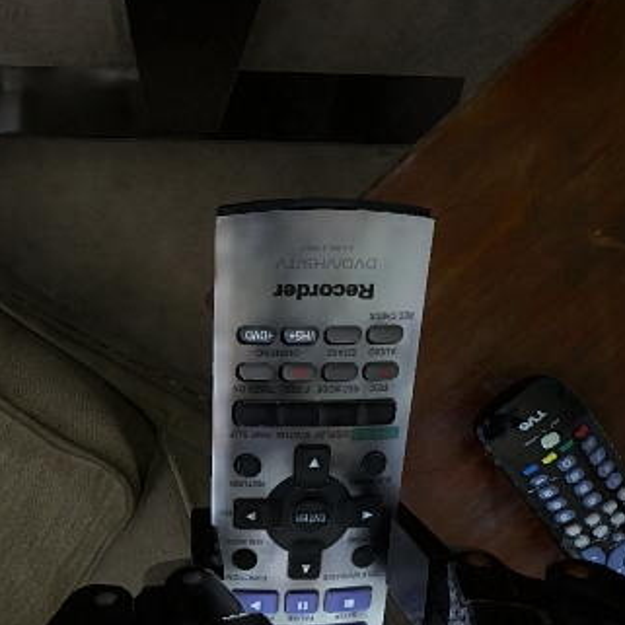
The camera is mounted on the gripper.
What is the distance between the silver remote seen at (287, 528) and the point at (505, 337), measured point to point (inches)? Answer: 7.9 in
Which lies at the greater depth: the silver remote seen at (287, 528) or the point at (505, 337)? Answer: The point at (505, 337)
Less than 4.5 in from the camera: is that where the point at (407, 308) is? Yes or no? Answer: No
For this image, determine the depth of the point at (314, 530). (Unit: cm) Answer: 14.2 cm
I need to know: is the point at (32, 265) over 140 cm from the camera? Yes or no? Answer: No
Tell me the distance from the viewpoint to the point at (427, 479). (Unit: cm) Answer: 30.7 cm
